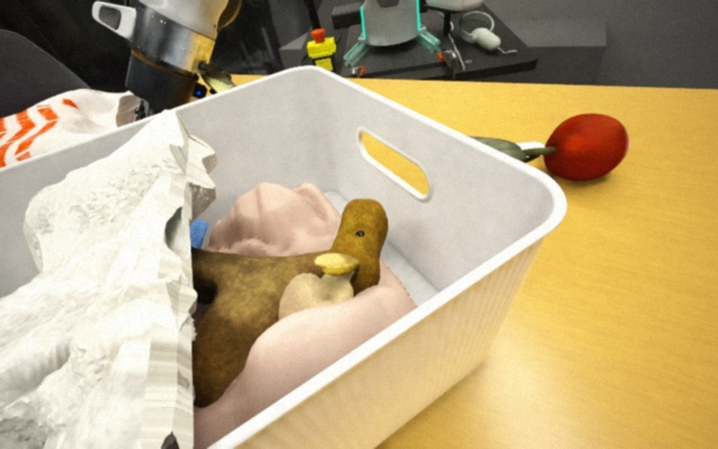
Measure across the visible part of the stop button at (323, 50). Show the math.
True size ≈ 7.5 cm
Endpoints: (307, 50), (335, 50)
Apparent size = 335 - 307 = 28 px
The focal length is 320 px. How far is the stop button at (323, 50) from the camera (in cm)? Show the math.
Depth = focal length * true size / apparent size = 320 * 7.5 / 28 = 85.7 cm
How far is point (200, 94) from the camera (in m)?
0.452
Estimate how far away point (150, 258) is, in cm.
12.7
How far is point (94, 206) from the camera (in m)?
0.178
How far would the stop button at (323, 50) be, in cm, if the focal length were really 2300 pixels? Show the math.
Depth = focal length * true size / apparent size = 2300 * 7.5 / 28 = 616.1 cm
